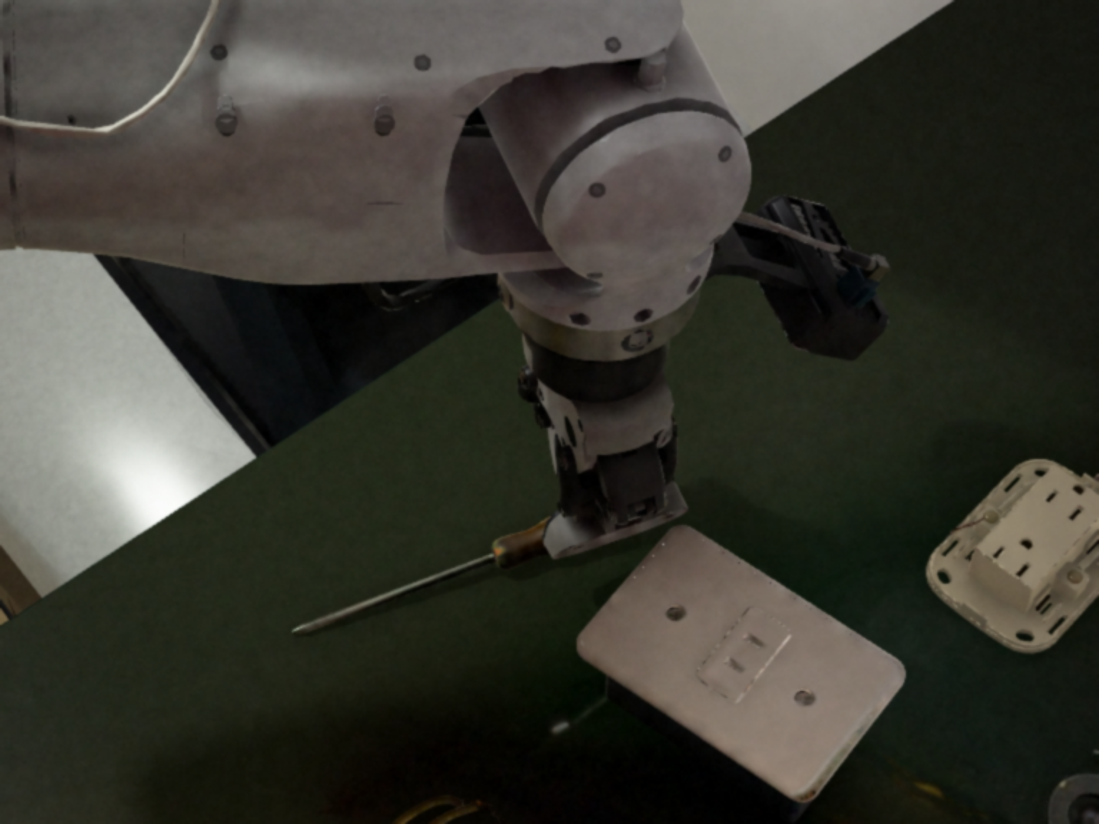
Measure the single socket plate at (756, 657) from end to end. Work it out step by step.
Actual span ≈ 11.4 cm
Edges: (619, 588), (853, 748)
Span in the image = sqrt((853 - 619)^2 + (748 - 588)^2) = 283 px
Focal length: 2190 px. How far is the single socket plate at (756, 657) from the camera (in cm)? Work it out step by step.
Depth = focal length * actual span / span in the image = 2190 * 11.4 / 283 = 88.2 cm
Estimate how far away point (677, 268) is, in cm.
75.0
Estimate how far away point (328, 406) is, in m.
1.484
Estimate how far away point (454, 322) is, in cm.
152.9
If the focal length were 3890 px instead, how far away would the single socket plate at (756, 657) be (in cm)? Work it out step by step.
Depth = focal length * actual span / span in the image = 3890 * 11.4 / 283 = 156.7 cm
